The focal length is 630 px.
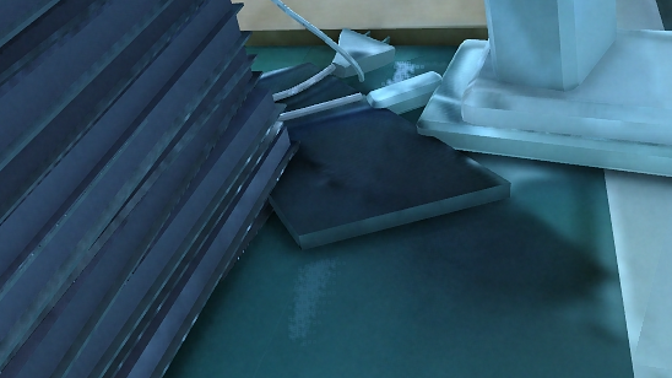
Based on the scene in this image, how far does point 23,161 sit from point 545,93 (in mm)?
215

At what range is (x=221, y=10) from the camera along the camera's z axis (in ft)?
0.859

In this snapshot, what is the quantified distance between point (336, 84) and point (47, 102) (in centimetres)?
20.8

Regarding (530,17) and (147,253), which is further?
(530,17)

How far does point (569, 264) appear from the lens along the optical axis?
0.785 feet

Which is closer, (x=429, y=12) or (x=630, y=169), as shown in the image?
(x=630, y=169)

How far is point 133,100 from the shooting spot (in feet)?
0.669

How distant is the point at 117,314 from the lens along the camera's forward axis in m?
0.193

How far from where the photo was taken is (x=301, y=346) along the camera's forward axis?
222mm

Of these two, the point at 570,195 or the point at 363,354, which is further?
the point at 570,195

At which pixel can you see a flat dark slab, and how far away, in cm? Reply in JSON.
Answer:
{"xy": [389, 179], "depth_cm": 28.1}

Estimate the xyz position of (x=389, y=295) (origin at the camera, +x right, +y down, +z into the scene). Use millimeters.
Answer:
(20, 40, 237)

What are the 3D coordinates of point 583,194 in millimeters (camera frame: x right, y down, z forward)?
(107, 2, 271)

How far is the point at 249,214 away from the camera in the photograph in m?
0.268

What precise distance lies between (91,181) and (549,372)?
0.154 m

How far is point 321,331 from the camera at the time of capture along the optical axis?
0.227 m

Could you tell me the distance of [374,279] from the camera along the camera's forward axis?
24.5 cm
